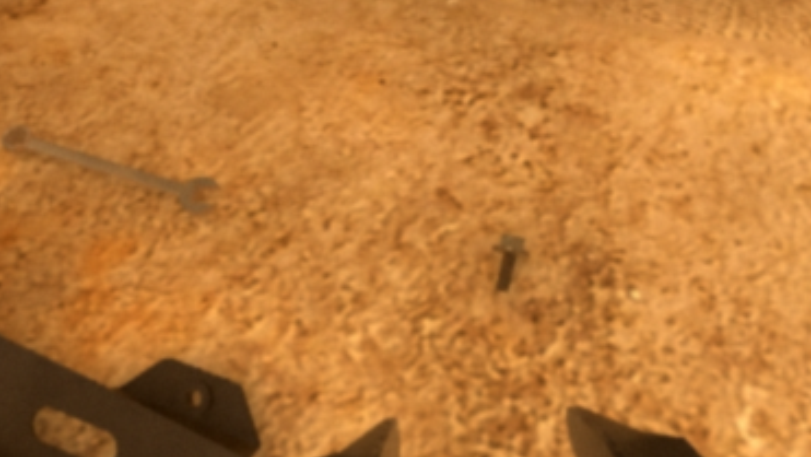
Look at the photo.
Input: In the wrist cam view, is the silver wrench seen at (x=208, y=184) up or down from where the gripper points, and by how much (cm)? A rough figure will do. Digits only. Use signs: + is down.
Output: -5
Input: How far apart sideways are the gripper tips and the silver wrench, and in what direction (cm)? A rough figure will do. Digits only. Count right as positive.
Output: -14
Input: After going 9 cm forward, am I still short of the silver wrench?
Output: yes
